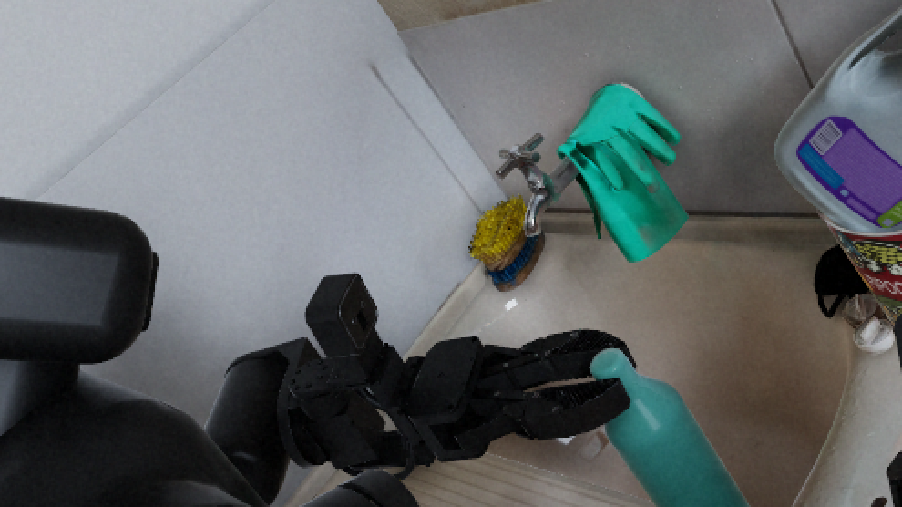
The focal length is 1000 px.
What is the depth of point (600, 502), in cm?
108.9
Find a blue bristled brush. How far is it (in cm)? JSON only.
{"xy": [529, 261], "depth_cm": 137.4}
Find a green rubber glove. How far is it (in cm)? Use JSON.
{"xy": [638, 219], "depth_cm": 110.6}
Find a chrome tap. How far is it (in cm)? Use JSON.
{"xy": [542, 201], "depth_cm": 104.3}
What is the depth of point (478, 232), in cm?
138.5
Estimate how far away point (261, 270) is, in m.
1.198
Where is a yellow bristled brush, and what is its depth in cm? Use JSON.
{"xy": [507, 239], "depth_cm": 135.5}
